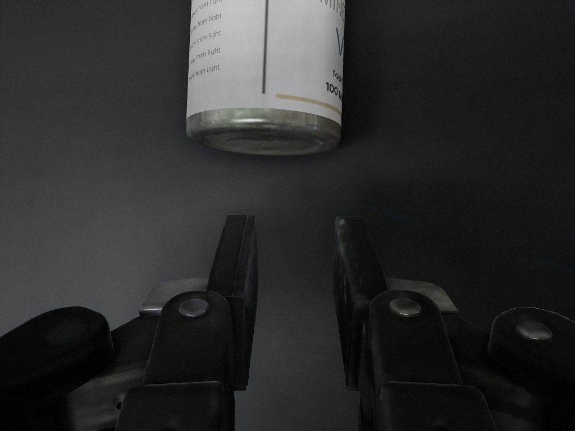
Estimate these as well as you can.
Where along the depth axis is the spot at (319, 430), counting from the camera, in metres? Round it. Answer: 0.19 m.
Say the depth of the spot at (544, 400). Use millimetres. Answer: 71 mm.
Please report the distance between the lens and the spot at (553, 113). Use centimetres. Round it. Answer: 19 cm.
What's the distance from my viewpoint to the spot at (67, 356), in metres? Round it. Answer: 0.07 m.
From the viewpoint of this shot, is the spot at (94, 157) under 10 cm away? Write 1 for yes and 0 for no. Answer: 0
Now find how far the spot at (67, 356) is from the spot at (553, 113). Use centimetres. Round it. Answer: 19 cm.
